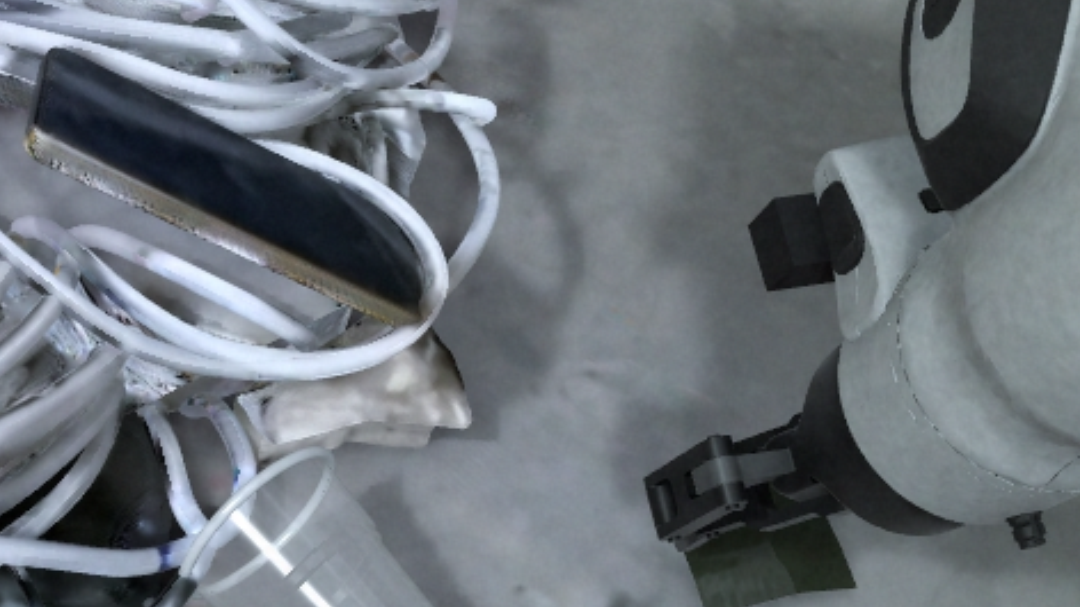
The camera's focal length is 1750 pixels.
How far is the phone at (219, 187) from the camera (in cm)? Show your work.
True size ≈ 17.1 cm
Edge pixels: (32, 95), (422, 288)
Size in the image = √((422 − 32)² + (288 − 95)²) = 435 px
Distance = focal length × true size ÷ size in the image = 1750 × 17.1 ÷ 435 = 68.8 cm
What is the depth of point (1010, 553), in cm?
75.7
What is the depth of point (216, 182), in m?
0.664
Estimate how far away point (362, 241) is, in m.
0.696
